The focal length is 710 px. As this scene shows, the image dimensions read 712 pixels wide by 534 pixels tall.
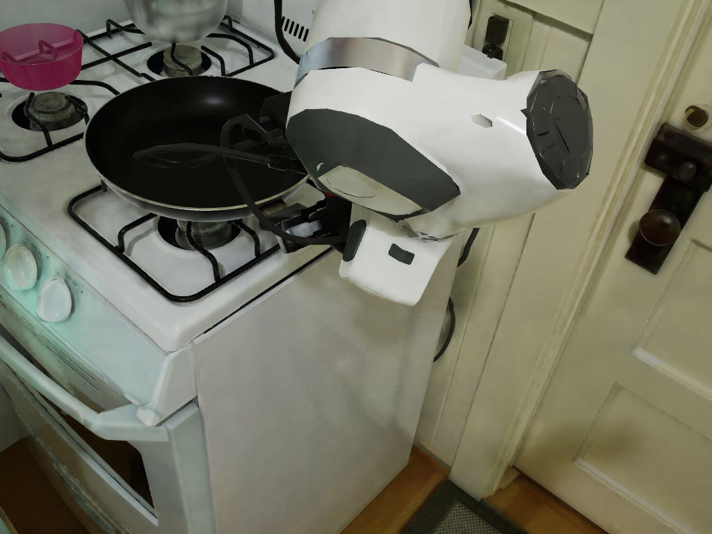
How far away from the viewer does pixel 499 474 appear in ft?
5.190

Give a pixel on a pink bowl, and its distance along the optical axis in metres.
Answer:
[37,55], 1.018 metres

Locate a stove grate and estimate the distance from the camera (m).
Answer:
[127,261], 0.780 m

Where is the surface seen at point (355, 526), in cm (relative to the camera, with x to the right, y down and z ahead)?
(-0.1, 56.4, 154.8)

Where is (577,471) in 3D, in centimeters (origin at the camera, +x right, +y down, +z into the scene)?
(47.7, 44.1, 153.7)

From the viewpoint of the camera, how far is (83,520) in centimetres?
138.8

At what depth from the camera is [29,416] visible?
1.272m

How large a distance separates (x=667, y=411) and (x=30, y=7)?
1273mm

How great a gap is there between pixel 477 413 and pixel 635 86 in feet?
2.515

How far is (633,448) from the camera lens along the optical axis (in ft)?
4.607

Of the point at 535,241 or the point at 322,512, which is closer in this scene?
the point at 535,241

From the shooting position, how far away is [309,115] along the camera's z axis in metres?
0.396

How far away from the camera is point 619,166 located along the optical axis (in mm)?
971

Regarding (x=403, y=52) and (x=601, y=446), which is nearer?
(x=403, y=52)

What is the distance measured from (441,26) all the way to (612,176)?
0.639 metres

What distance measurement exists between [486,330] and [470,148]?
96.2 cm

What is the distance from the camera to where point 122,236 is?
0.780 m

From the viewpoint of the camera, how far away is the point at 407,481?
1.634m

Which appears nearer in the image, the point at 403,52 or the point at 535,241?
the point at 403,52
